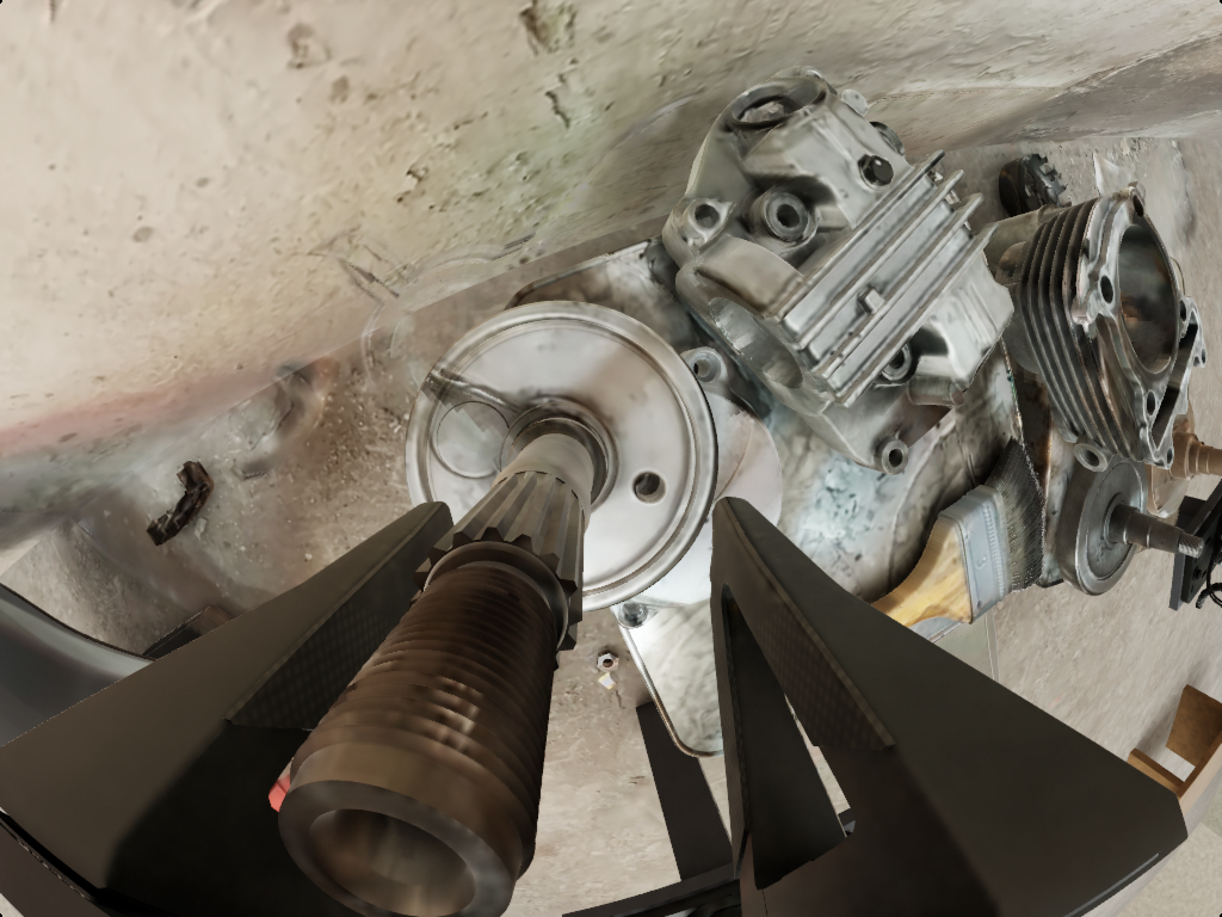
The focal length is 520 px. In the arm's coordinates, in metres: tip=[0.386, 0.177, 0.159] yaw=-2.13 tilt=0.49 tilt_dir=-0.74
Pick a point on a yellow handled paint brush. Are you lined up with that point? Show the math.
Yellow handled paint brush: at (977, 570)
Spot straight below the gripper: (570, 457)
Offset right in the image: about 0.199 m
Offset up in the image: about -0.060 m
Image right, in the arm's axes = (cos(yaw), sin(yaw)) = (cos(-2.13), sin(-2.13)) = (-0.531, -0.848)
Image up, in the arm's axes = (-sin(yaw), cos(yaw)) = (0.848, -0.531)
Move = offset right * image right + offset up * image up = 0.199 * (-0.531, -0.848) + (-0.060) * (0.848, -0.531) = (-0.157, -0.137) m
Goal = tip + move = (0.386, 0.177) + (-0.157, -0.137) = (0.229, 0.040) m
Distance to move = sqrt((-0.157)^2 + (-0.137)^2) = 0.208 m
Lined up (within 0.02 m)? 0.208 >= 0.02, so no
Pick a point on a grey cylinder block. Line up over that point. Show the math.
Grey cylinder block: at (1068, 272)
Spot straight below the gripper: (570, 457)
Offset right in the image: about 0.198 m
Offset up in the image: about 0.079 m
Image right, in the arm's axes = (cos(yaw), sin(yaw)) = (cos(-2.13), sin(-2.13)) = (-0.531, -0.848)
Image up, in the arm's axes = (-sin(yaw), cos(yaw)) = (0.848, -0.531)
Move = offset right * image right + offset up * image up = 0.198 * (-0.531, -0.848) + 0.079 * (0.848, -0.531) = (-0.038, -0.210) m
Goal = tip + move = (0.386, 0.177) + (-0.038, -0.210) = (0.348, -0.033) m
Distance to move = sqrt((-0.038)^2 + (-0.210)^2) = 0.213 m
Lined up before moving (within 0.02 m)? 0.213 >= 0.02, so no
